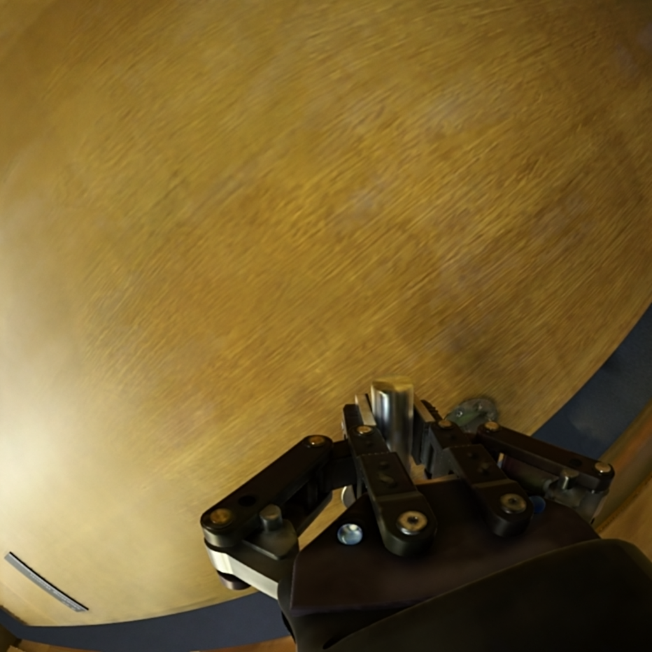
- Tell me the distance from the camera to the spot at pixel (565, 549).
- Approx. 2.9 cm.
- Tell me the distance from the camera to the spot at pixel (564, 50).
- Approx. 13.1 cm.
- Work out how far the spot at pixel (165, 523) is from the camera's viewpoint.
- Approx. 21.1 cm.
